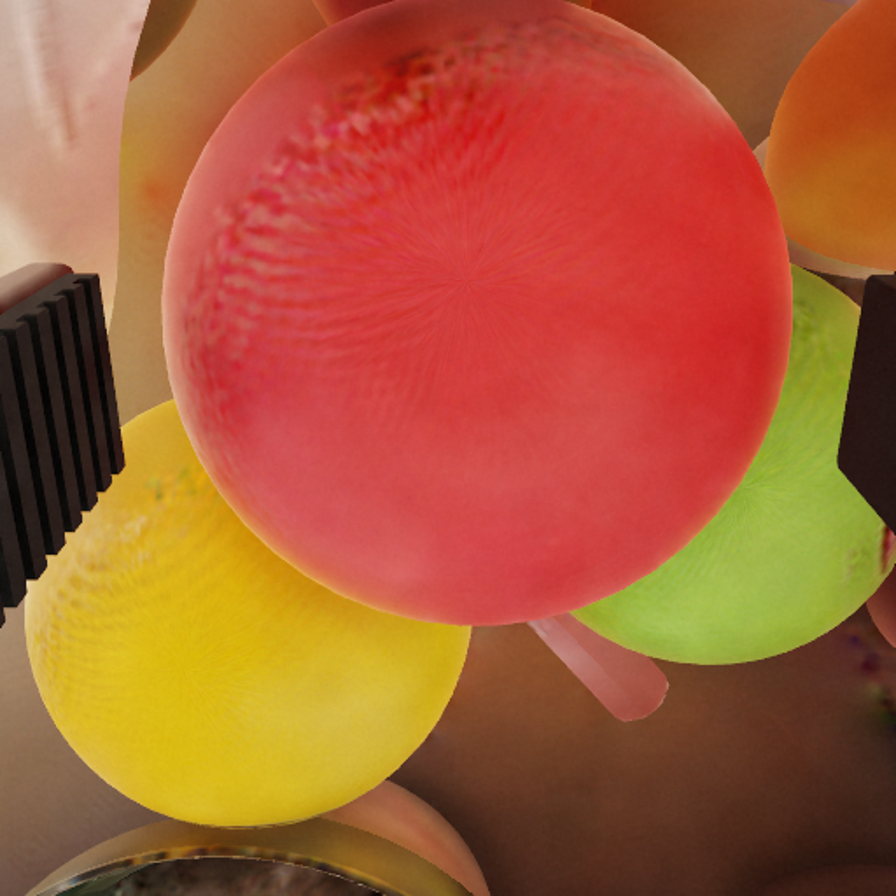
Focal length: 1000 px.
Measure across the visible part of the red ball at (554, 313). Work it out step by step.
True span: about 6.1 cm
Edges: (163, 313), (792, 313)
Span in the image = 792 - 163 = 629 px
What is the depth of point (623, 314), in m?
0.083
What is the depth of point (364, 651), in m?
0.133
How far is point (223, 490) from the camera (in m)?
0.104
